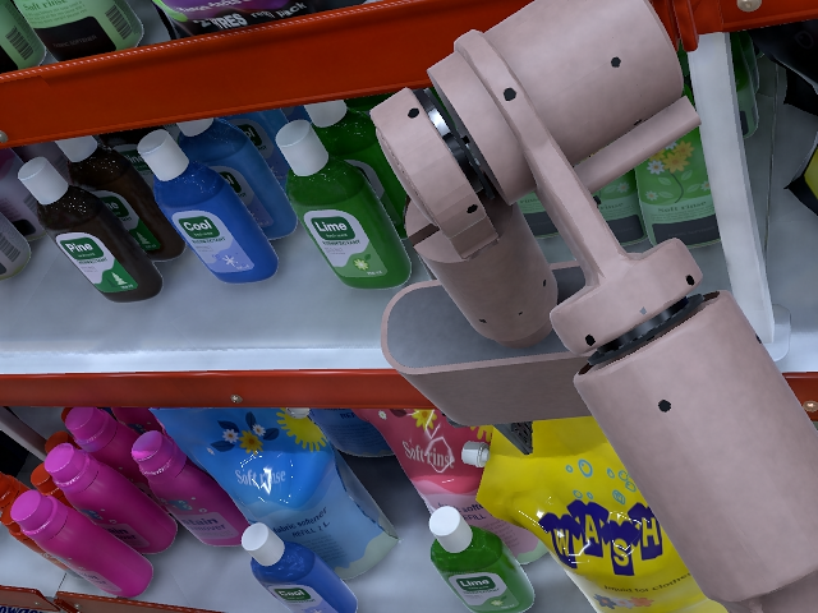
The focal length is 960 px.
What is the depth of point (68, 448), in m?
1.090
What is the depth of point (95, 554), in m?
1.094
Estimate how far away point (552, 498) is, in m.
0.835
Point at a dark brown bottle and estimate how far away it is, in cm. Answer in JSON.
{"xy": [122, 270], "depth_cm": 93.5}
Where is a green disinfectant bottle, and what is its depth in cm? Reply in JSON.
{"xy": [479, 568], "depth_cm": 88.3}
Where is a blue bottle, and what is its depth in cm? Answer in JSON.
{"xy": [212, 227], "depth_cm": 86.3}
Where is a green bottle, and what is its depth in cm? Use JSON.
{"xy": [343, 192], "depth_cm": 75.9}
